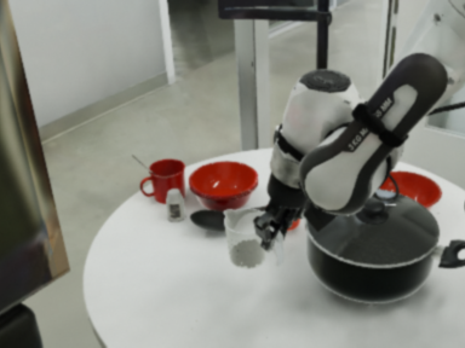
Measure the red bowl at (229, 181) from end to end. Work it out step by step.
Physical size ≈ 16.2 cm
Opposite edges: (188, 178), (257, 178)
Apparent size = 257 - 188 = 69 px
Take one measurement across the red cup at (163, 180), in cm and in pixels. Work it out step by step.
Physical size ≈ 11.3 cm
Opposite edges: (163, 159), (163, 204)
Apparent size = 204 - 159 = 45 px
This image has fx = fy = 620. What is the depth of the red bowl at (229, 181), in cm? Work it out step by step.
Distance = focal length * physical size / apparent size = 620 * 16.2 / 69 = 145.6 cm
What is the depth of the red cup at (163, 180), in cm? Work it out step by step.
Distance = focal length * physical size / apparent size = 620 * 11.3 / 45 = 155.7 cm
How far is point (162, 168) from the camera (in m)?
1.520
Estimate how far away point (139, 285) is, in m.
1.230
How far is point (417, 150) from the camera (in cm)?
272.3
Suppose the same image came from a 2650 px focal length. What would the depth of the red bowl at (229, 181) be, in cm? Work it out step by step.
Distance = focal length * physical size / apparent size = 2650 * 16.2 / 69 = 622.2 cm
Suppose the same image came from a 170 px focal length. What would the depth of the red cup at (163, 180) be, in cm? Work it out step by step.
Distance = focal length * physical size / apparent size = 170 * 11.3 / 45 = 42.7 cm
